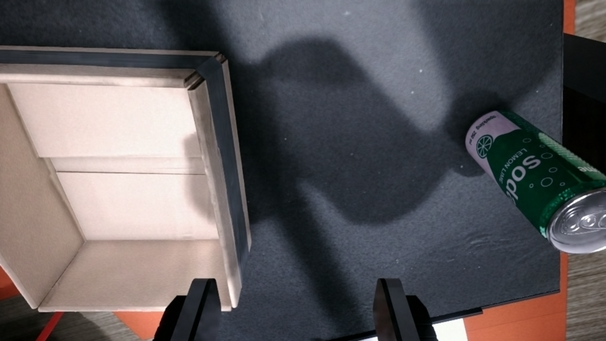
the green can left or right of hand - right
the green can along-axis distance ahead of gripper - 4.3in
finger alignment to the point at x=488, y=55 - right by 6.3in and up by 1.4in
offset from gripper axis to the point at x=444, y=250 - right by 6.8in and down by 7.4in
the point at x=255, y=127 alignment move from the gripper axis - left by 1.7in and down by 1.2in
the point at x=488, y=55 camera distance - 11.1in
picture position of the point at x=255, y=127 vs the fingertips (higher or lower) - higher
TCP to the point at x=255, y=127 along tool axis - 8.5in
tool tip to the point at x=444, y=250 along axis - 8.4in
